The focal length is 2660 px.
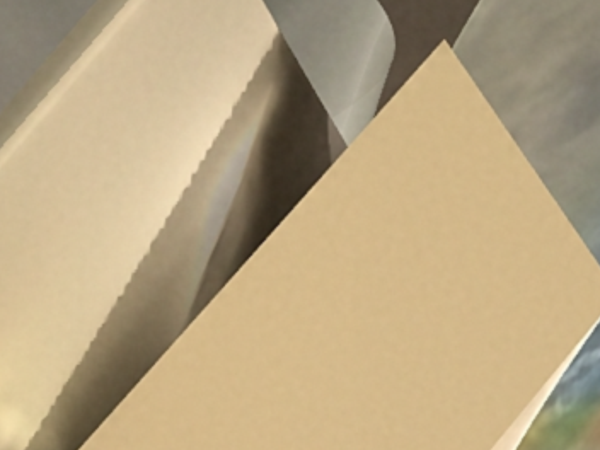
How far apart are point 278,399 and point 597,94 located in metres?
0.362

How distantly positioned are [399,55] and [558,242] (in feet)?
3.285

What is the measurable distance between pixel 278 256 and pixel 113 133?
50 mm

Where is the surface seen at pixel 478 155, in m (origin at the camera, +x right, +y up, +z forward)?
(0.045, 0.017, 0.666)

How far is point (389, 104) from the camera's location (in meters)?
0.671

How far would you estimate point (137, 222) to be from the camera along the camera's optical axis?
25.77 inches

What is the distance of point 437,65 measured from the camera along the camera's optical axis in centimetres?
67.8

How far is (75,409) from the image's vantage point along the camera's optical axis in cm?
64.2

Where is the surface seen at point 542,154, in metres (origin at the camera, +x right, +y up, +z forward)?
(0.089, 0.026, 0.970)

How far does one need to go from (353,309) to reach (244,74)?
0.257 feet

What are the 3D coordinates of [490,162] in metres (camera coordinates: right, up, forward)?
(0.048, 0.016, 0.665)

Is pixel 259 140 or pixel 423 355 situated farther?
pixel 259 140

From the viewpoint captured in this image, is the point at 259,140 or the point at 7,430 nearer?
the point at 7,430

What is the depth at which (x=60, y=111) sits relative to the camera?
620 mm

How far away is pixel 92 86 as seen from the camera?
628 mm

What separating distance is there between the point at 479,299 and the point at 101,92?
104mm

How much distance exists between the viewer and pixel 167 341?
0.672m

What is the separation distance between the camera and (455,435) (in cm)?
63.0

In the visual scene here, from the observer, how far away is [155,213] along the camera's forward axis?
661mm
